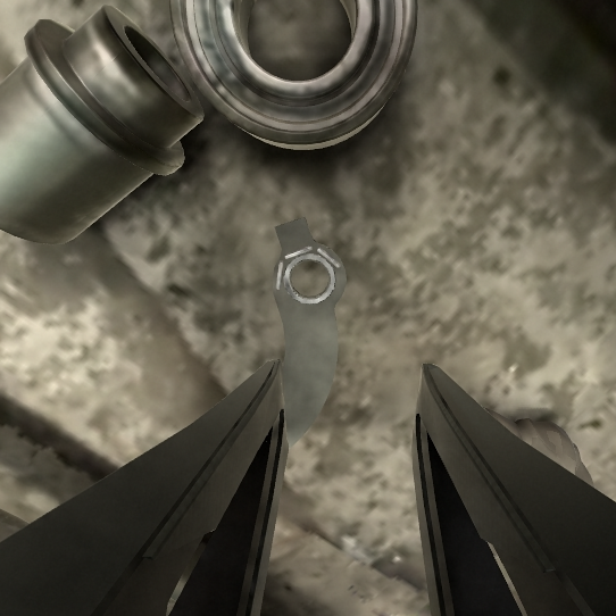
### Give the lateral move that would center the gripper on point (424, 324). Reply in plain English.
The lateral offset of point (424, 324) from the gripper fingertips is 0.023m right.

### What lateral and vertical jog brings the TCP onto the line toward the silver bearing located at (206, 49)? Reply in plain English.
In its own frame, the gripper should go toward the silver bearing by 0.031m left and 0.073m up.

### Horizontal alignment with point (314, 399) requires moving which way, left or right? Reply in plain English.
With the gripper as reference, point (314, 399) sits to the left.

